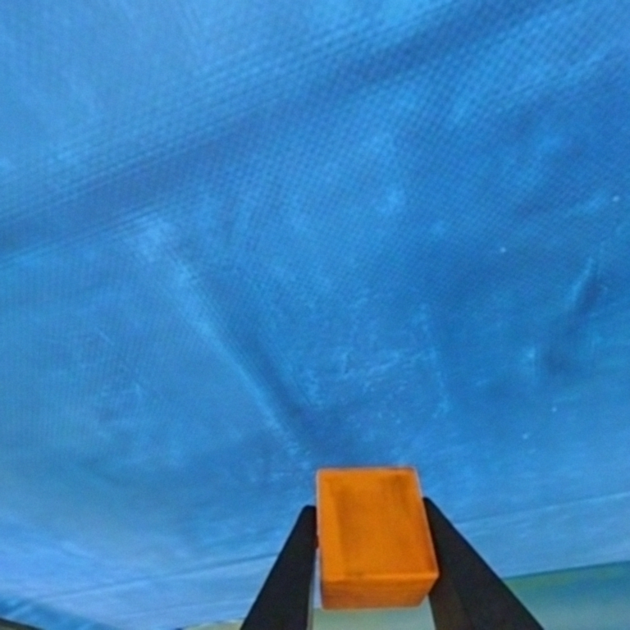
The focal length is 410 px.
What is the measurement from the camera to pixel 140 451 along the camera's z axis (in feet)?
0.670

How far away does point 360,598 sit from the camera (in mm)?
96

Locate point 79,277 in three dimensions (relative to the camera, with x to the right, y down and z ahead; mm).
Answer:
(-77, -12, 133)

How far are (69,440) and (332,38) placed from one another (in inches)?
7.93

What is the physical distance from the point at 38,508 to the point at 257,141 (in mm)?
256

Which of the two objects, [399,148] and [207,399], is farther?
[207,399]

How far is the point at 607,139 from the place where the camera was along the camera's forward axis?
0.362ft

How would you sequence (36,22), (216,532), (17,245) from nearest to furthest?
(36,22)
(17,245)
(216,532)

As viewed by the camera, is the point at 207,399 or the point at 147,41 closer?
the point at 147,41

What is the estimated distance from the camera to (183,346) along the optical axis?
0.512 ft

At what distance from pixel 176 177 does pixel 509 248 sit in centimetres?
10.4

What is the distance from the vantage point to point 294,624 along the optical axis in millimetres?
77

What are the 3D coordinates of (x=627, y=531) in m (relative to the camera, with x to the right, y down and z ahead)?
(0.234, 0.162, 0.305)

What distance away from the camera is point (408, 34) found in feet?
0.304

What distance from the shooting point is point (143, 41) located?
9.1 cm

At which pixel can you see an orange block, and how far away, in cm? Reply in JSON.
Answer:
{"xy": [371, 551], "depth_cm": 9.0}

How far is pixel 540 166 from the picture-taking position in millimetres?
114

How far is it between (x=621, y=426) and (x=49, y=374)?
26.8 centimetres
